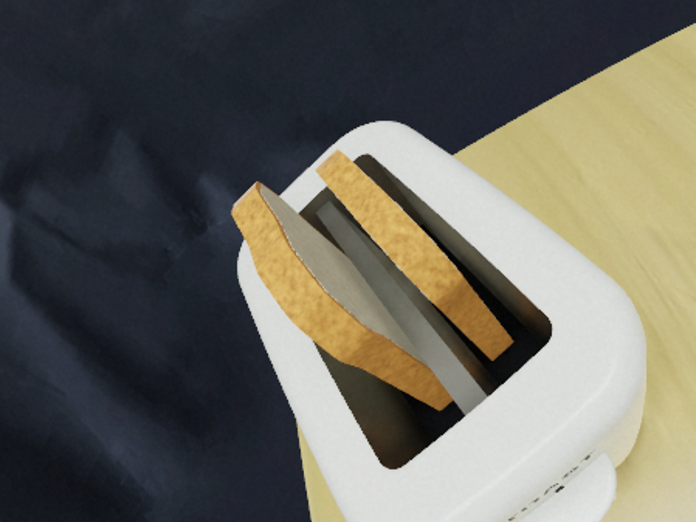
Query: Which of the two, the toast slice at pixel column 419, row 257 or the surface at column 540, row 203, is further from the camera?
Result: surface at column 540, row 203
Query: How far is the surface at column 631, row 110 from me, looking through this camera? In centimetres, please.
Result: 33.3
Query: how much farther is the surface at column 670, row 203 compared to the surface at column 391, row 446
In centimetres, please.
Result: 11.2
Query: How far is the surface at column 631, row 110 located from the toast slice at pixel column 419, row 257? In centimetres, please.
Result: 31.8
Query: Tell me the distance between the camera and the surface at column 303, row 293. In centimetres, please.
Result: 14.1
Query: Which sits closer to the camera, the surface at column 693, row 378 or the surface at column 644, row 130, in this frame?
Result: surface at column 693, row 378
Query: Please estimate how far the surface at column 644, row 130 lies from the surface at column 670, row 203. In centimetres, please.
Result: 7.9
